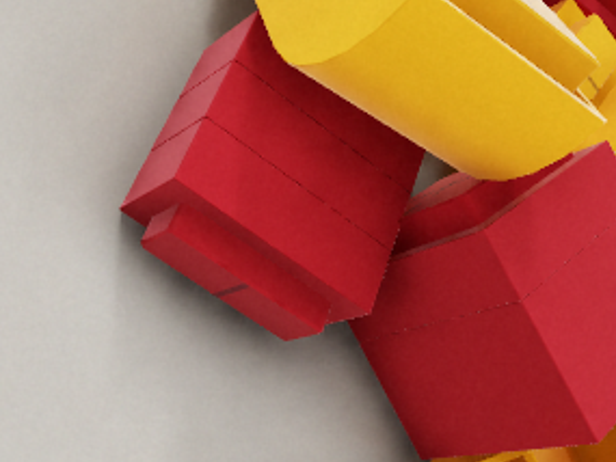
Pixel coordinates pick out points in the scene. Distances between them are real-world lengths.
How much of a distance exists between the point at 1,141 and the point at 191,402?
0.135 feet

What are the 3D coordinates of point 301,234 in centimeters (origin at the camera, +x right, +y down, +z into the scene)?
(-0.1, 0.0, 12.1)

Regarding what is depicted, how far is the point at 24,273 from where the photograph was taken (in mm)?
116

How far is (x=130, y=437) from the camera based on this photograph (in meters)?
0.119

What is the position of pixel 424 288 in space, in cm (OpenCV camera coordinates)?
(1.5, 0.7, 12.8)

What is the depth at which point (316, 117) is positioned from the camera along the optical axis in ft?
0.417

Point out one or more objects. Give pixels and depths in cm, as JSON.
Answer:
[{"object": "red block", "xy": [467, 337], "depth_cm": 12.7}, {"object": "large yellow block", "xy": [467, 83], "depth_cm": 10.6}]

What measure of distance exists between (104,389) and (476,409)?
0.049m

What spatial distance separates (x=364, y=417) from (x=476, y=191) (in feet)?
0.126

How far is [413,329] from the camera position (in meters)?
0.133

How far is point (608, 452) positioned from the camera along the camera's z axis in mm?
160

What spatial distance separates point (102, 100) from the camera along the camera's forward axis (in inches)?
5.03

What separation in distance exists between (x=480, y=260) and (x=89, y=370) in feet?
0.162

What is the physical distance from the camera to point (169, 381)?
12.4cm

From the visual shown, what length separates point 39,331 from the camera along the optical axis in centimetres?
11.5
